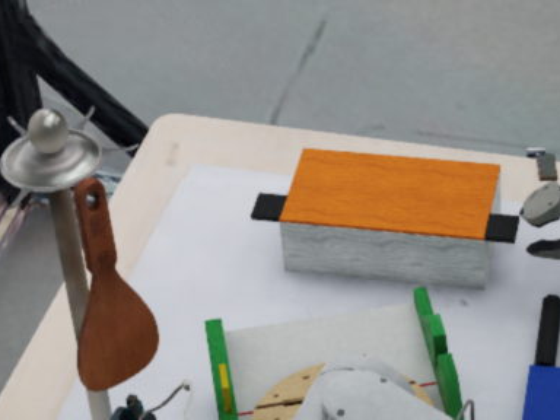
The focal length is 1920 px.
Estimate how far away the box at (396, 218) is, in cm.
195.6
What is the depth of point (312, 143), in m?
2.189
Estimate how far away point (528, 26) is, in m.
3.413
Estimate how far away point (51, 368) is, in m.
1.935
